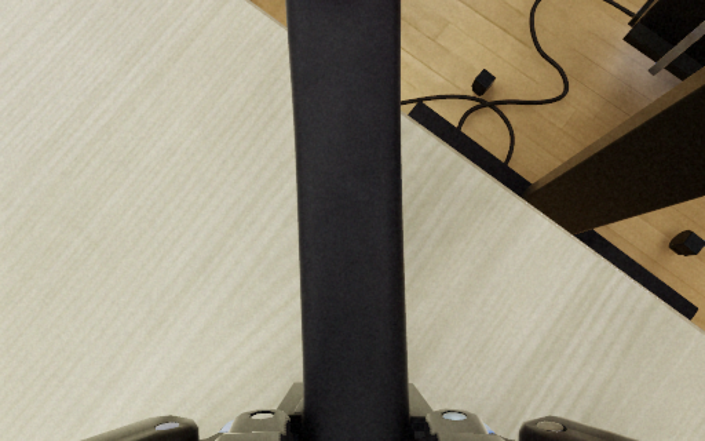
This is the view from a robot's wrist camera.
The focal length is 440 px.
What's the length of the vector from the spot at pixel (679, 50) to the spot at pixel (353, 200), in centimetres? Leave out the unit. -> 24
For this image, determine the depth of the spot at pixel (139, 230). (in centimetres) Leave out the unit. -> 19
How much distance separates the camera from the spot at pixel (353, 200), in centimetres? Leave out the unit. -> 10
